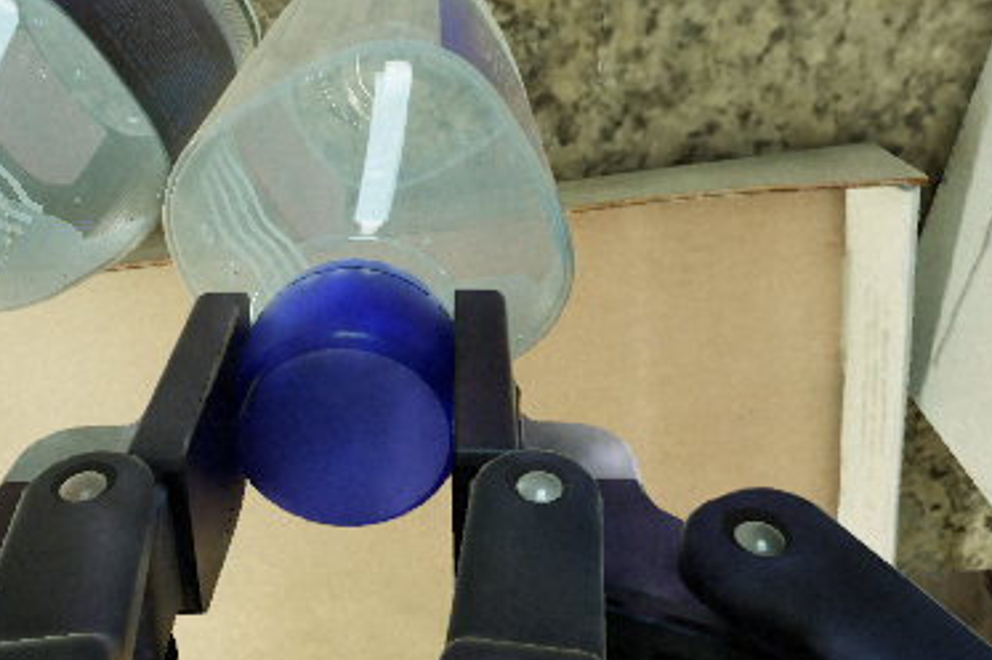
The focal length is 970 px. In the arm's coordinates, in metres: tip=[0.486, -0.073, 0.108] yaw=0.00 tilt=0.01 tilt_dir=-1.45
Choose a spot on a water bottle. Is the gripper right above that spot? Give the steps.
Water bottle: at (376, 134)
Where the gripper would land: (394, 61)
Error right in the picture ~ 0.003 m
Error up in the picture ~ 0.024 m, ignoring height (the point only appears below the landing spot because of the viewpoint)
Picture right, in the arm's axes = (cos(yaw), sin(yaw)) = (cos(0.00), sin(0.00)) = (1.000, 0.000)
Picture up, in the arm's axes = (-sin(yaw), cos(yaw)) = (0.000, 1.000)
Move = error right * picture right + error up * picture up = 0.003 * (1.000, 0.000) + 0.024 * (0.000, 1.000) = (0.003, 0.024) m
Goal = tip + move = (0.486, -0.073) + (0.003, 0.024) = (0.489, -0.049) m
Distance to move = sqrt(0.003**2 + 0.024**2) = 0.024 m
Lined up (within 0.02 m)? 0.024 >= 0.02, so no
